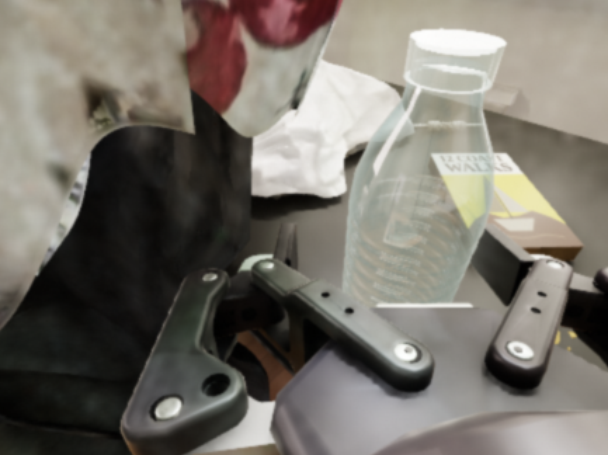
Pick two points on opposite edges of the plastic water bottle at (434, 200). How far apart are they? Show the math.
Real span ≈ 5.4 cm
Edges: (351, 190), (489, 208)
Span in pixels = √((489 - 351)² + (208 - 190)²) = 139 px
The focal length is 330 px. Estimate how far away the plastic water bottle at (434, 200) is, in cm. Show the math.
Distance from the camera = focal length × real span / span in pixels = 330 × 5.4 / 139 = 12.8 cm
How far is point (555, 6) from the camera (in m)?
0.752
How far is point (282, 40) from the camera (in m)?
0.118
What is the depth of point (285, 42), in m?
0.120
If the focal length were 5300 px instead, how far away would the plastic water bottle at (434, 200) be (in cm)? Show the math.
Distance from the camera = focal length × real span / span in pixels = 5300 × 5.4 / 139 = 205.9 cm
